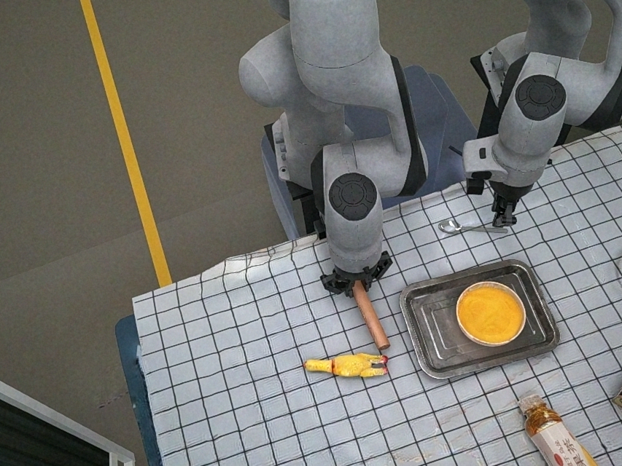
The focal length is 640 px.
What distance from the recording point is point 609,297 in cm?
117.6

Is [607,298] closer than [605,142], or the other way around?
[607,298]

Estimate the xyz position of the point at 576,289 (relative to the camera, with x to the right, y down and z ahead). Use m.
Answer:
(0.491, 0.105, 1.189)

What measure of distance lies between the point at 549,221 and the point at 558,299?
16.5cm

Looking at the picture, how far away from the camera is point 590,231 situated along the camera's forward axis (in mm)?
1244

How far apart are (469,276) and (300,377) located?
367mm

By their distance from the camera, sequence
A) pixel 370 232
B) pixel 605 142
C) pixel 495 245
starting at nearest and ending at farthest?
pixel 370 232 < pixel 495 245 < pixel 605 142

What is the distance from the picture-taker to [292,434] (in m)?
1.101

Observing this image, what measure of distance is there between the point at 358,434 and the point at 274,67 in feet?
2.066

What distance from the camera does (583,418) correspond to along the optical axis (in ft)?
3.537

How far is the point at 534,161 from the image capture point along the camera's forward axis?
38.81 inches

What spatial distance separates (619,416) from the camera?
42.35 inches

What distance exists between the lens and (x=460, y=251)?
1.244 m

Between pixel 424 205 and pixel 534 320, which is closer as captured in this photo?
pixel 534 320

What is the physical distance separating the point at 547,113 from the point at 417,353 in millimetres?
469

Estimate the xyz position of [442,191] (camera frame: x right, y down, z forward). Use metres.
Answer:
(0.270, -0.084, 1.311)

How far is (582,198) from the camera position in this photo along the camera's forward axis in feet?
4.194
